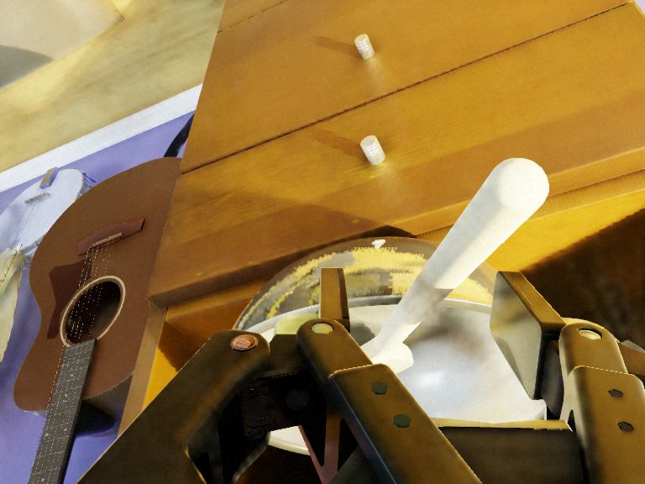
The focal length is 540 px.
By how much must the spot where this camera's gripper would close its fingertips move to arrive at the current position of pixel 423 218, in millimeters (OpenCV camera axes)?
(28, -31, 136)

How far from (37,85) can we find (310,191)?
144.5 centimetres

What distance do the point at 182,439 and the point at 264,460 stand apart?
38.4 cm

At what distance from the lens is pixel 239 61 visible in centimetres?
52.9

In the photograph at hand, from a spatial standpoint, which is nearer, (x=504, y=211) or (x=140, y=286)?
(x=504, y=211)

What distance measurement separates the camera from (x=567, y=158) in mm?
285

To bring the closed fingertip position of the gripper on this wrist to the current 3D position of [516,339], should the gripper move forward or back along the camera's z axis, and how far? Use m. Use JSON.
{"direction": "back", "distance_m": 0.024}

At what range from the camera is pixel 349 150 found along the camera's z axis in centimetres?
37.0

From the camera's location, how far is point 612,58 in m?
0.314

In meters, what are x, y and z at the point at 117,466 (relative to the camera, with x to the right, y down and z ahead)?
(-0.031, 0.034, 0.083)

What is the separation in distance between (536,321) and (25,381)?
0.849 m

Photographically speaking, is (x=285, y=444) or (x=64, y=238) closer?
(x=285, y=444)

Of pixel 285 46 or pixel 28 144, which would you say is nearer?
pixel 285 46

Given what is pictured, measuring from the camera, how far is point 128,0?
4.325 feet

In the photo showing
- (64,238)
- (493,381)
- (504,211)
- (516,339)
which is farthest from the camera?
(64,238)

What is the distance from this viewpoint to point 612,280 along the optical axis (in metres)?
0.332

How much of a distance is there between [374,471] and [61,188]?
134.7cm

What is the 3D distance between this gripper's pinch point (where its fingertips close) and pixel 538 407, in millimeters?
184

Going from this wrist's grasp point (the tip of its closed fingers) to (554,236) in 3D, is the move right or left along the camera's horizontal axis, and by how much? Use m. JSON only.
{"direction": "right", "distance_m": 0.100}

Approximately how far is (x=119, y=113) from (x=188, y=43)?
0.331 metres

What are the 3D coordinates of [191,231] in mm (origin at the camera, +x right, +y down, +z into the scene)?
(-96, -8, 395)

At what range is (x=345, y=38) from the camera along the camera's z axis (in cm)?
46.6

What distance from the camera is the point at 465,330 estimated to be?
13.87 inches

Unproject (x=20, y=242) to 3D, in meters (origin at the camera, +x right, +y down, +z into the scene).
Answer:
(-0.665, 0.001, 1.185)

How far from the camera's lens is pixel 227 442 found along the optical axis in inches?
4.73

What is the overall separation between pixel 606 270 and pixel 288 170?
0.217 meters

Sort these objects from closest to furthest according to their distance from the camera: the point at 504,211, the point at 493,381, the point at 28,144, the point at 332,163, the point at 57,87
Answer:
1. the point at 504,211
2. the point at 493,381
3. the point at 332,163
4. the point at 57,87
5. the point at 28,144
